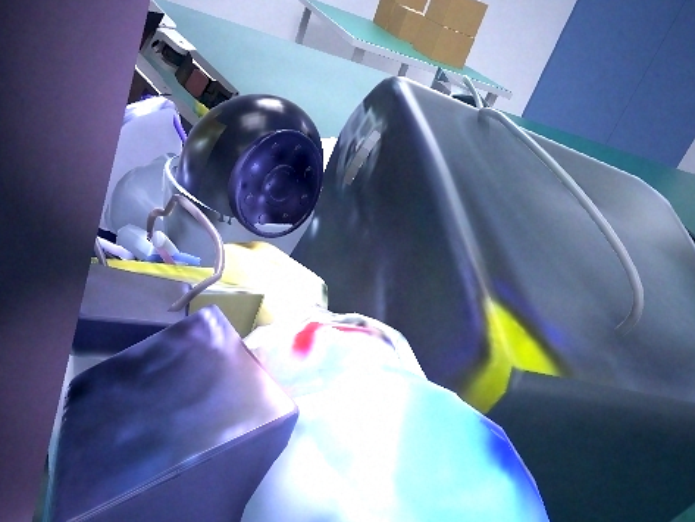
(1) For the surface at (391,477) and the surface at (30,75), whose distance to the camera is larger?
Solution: The surface at (391,477).
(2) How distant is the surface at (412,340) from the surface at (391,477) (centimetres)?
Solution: ~12.3cm.
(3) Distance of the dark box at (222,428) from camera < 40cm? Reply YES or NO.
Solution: YES.
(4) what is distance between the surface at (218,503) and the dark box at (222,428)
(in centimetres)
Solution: ~2.6cm.
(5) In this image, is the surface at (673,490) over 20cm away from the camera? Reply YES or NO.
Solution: YES.
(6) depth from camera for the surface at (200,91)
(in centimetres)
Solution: ~71.0cm.
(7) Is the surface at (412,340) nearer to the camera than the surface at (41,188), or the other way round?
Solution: The surface at (41,188).
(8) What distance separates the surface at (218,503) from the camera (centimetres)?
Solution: ~18.6cm.
